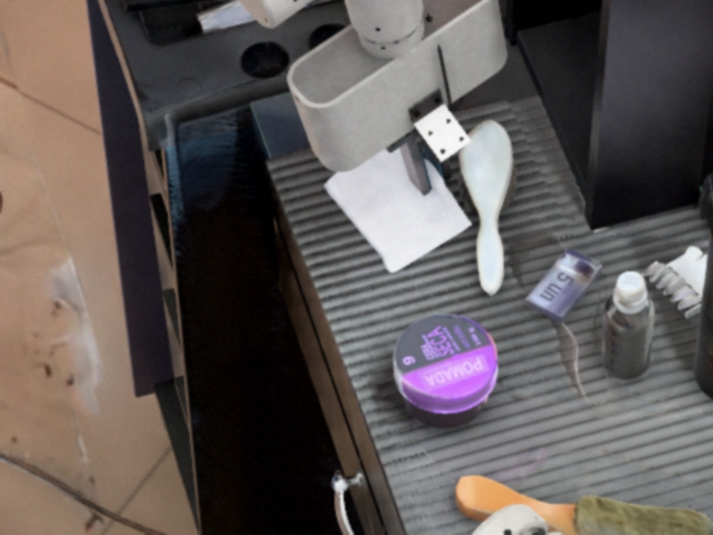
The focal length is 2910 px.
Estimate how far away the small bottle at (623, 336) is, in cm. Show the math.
Actual size ≈ 3.5 cm
Endpoints: (603, 335), (652, 339)
Size in pixels = √((652 − 603)² + (339 − 335)²) = 49 px
Distance = focal length × actual size / size in pixels = 2910 × 3.5 / 49 = 207.9 cm
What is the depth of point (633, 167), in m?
2.133
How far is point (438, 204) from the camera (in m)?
2.181
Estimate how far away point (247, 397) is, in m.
2.598
